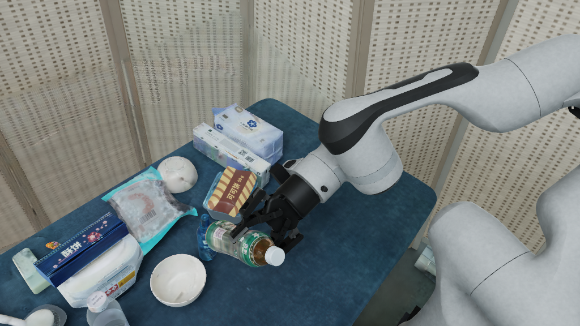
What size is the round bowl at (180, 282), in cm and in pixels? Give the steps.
Actual size ≈ 11.6 cm
Edge pixels: (150, 280), (205, 280)
Apparent size = 205 − 150 = 55 px
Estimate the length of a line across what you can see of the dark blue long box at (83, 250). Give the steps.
Actual size ≈ 6.2 cm
Edge pixels: (73, 236), (91, 261)
Apparent size = √((91 − 73)² + (261 − 236)²) = 31 px
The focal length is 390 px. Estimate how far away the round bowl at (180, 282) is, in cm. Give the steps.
Distance = focal length × actual size ÷ apparent size = 390 × 11.6 ÷ 55 = 82.3 cm
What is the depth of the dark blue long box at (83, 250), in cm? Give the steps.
Distance = focal length × actual size ÷ apparent size = 390 × 6.2 ÷ 31 = 78.0 cm
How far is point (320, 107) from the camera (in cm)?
135.6
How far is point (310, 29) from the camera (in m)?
1.205
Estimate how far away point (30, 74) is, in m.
1.305
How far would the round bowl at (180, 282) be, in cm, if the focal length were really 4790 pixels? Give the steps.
Distance = focal length × actual size ÷ apparent size = 4790 × 11.6 ÷ 55 = 1010.3 cm
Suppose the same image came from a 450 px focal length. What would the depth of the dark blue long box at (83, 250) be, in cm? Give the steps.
Distance = focal length × actual size ÷ apparent size = 450 × 6.2 ÷ 31 = 90.0 cm
